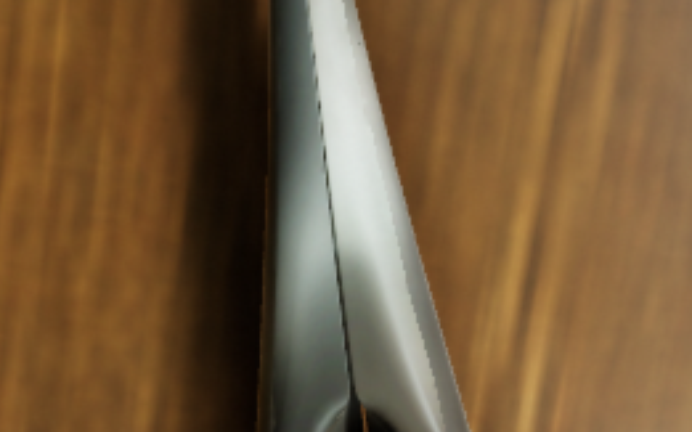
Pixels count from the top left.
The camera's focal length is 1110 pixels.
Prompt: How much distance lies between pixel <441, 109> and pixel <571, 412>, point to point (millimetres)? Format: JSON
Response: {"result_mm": 29}

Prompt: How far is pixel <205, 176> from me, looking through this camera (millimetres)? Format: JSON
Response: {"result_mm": 95}

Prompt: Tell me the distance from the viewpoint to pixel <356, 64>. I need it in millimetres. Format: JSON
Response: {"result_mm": 82}

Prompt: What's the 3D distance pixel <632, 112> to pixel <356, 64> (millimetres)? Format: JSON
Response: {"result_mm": 27}

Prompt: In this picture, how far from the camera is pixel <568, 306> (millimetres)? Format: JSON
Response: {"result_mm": 96}

